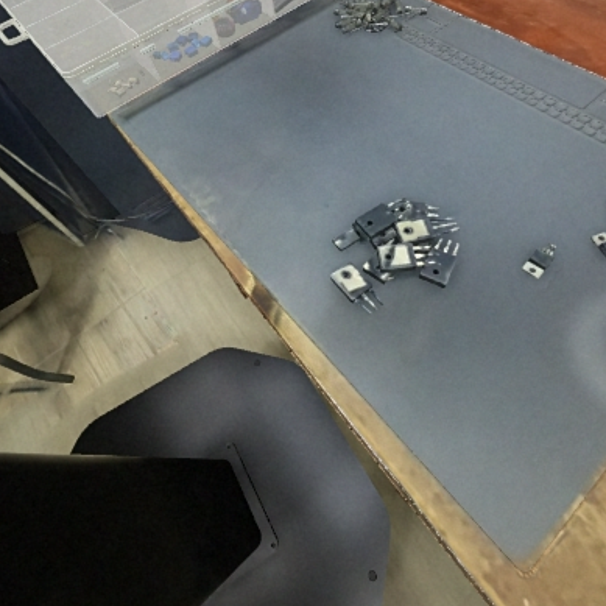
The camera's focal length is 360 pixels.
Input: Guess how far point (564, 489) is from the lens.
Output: 16 centimetres
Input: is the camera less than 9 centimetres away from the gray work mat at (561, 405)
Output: no
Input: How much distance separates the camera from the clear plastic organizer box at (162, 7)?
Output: 30 centimetres
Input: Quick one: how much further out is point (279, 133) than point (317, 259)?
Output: 5 centimetres
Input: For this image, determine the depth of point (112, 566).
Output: 25 centimetres
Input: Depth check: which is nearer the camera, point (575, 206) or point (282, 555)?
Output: point (575, 206)
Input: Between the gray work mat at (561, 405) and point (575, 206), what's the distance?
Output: 13 centimetres
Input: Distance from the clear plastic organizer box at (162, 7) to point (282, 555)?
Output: 72 centimetres
